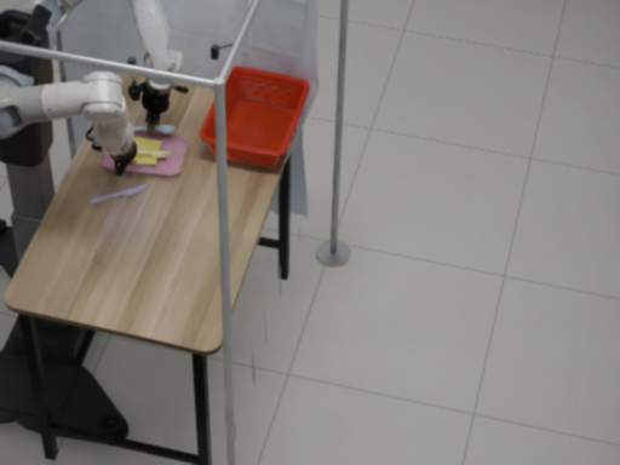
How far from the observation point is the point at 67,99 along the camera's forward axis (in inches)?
147.76

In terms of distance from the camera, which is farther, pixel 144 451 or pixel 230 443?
pixel 144 451

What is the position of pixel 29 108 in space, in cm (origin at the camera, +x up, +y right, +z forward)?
(31.3, -70.7, 378.0)

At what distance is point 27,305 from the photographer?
3983 mm

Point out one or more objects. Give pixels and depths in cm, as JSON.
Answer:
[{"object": "red plastic basket", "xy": [256, 121], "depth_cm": 449.5}]

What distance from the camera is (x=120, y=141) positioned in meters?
3.982

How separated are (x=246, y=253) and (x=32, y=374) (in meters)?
0.710

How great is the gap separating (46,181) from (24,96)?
55.2 centimetres

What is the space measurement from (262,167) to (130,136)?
1.514 feet

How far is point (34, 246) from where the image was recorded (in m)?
4.131

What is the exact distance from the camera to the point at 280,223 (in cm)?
486.3

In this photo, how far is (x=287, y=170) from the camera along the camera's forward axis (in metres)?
4.681

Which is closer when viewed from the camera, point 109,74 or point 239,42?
point 239,42

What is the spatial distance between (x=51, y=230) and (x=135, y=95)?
0.456m

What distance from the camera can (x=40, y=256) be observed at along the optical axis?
13.474 feet

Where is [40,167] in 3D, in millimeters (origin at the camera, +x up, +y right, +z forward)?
(183, -759, 4226)

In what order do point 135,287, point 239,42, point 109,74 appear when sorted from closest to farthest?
point 239,42, point 109,74, point 135,287

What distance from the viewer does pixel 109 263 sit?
161.16 inches
